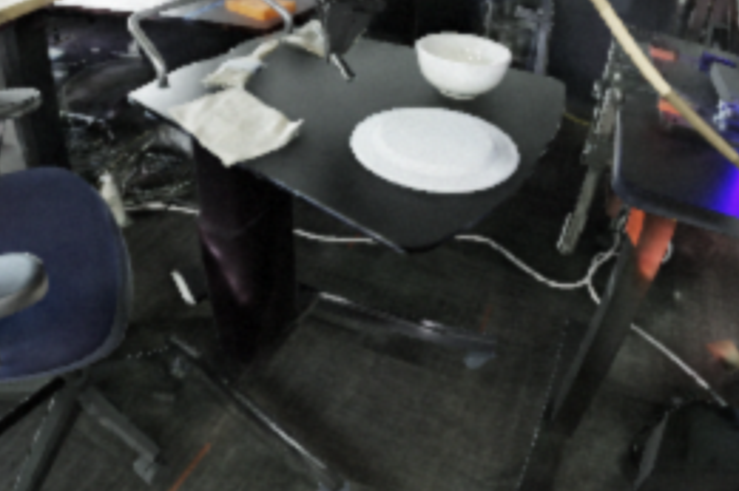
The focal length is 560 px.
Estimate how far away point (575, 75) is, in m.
2.220
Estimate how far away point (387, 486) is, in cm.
94.0
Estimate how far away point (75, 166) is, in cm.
180.2
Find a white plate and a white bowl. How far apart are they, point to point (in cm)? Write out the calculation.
White plate: pixel (399, 157), depth ≈ 58.6 cm
White bowl: pixel (453, 69), depth ≈ 69.6 cm
Gap across the image ≈ 13.9 cm
Depth gap = 69.6 - 58.6 = 11.0 cm
Distance = √(gap across the image² + depth gap²) = √(13.9² + 11.0²) = 17.7 cm
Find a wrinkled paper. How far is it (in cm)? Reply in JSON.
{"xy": [231, 123], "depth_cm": 64.7}
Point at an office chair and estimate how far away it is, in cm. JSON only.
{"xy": [21, 324], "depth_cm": 59.5}
